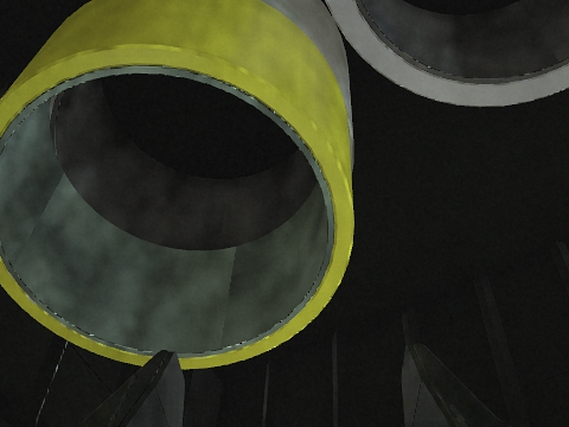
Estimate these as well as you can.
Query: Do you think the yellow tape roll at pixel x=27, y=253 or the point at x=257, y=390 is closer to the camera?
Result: The yellow tape roll at pixel x=27, y=253.
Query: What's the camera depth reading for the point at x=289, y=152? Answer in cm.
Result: 28.3 cm.
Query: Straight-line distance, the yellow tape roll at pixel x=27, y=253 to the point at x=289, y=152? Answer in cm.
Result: 11.1 cm.
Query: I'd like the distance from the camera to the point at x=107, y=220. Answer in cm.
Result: 24.4 cm.
